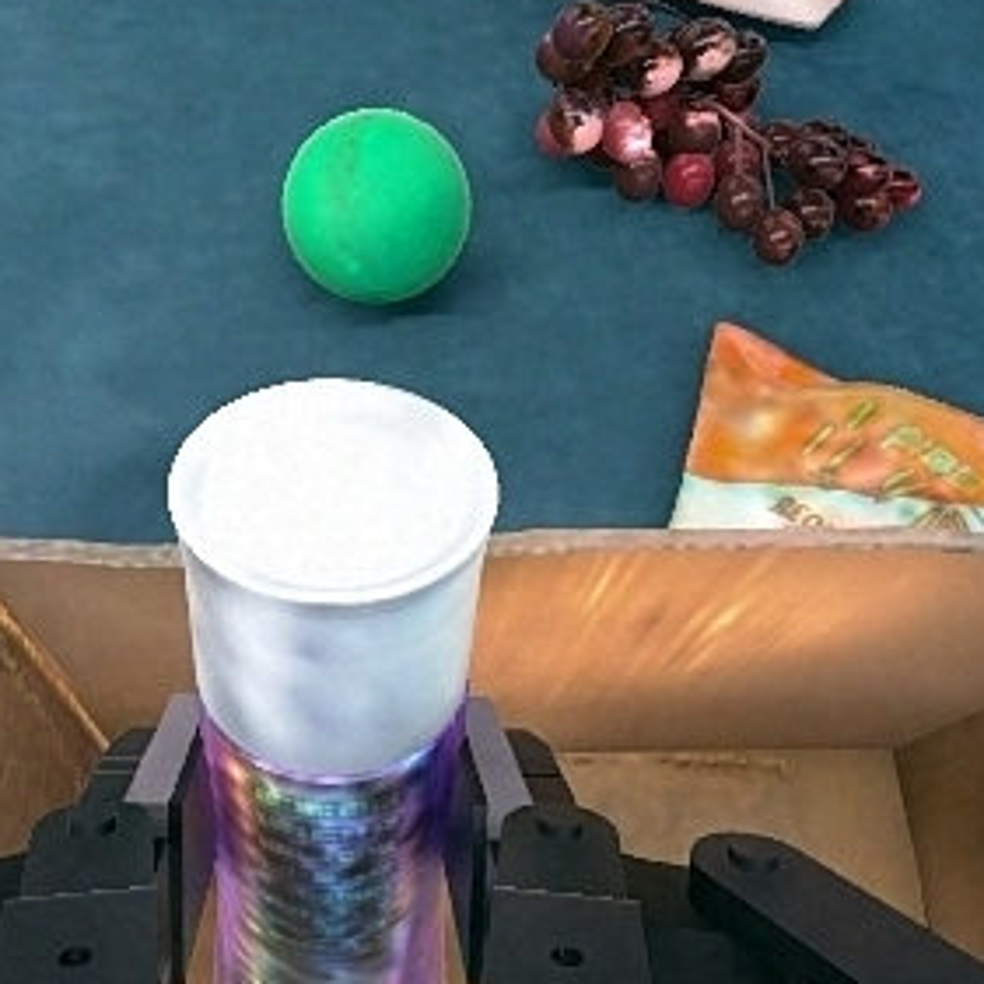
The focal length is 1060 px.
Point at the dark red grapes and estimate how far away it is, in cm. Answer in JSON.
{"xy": [695, 71], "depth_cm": 36.3}
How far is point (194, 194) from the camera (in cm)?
39.6
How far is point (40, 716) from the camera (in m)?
0.22
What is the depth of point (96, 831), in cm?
10.6
